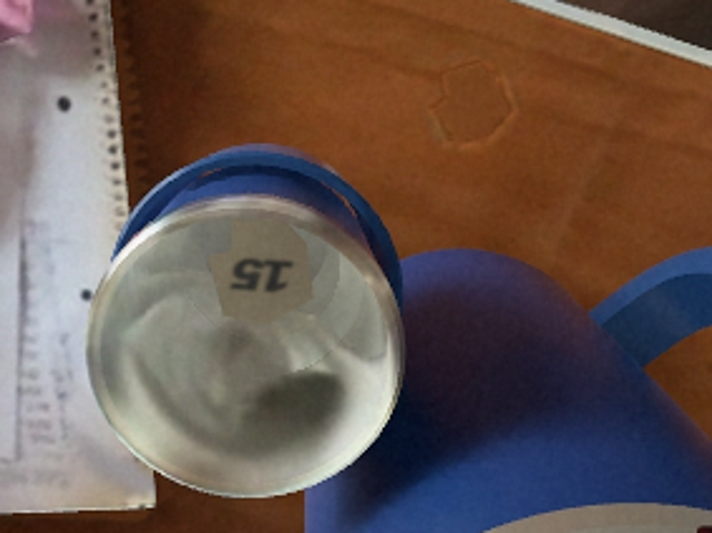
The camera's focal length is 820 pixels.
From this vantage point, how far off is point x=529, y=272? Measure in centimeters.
Roughly 32 cm from the viewpoint.
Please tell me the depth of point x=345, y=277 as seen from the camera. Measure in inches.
About 9 in.
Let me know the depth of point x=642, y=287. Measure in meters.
It's about 0.29 m away.
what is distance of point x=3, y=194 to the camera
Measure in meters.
About 0.33 m from the camera.
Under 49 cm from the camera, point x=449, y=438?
yes
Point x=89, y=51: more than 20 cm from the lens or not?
yes
